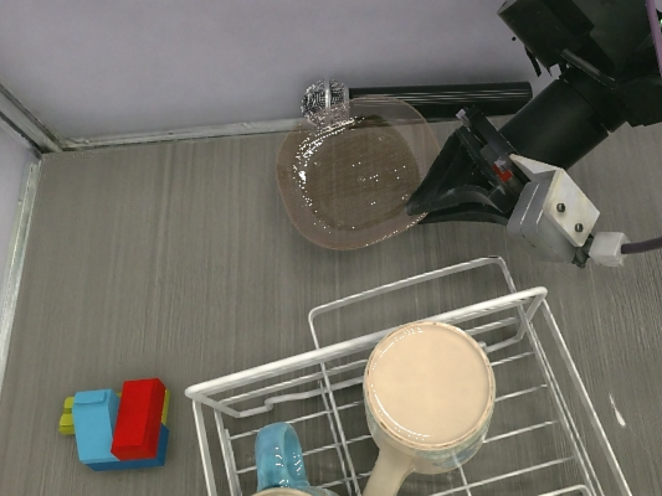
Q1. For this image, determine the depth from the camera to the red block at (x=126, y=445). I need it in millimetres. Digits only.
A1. 511

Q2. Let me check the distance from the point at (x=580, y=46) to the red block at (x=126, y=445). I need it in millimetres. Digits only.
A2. 451

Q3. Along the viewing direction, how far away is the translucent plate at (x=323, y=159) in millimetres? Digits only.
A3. 593

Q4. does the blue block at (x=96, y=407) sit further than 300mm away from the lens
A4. yep

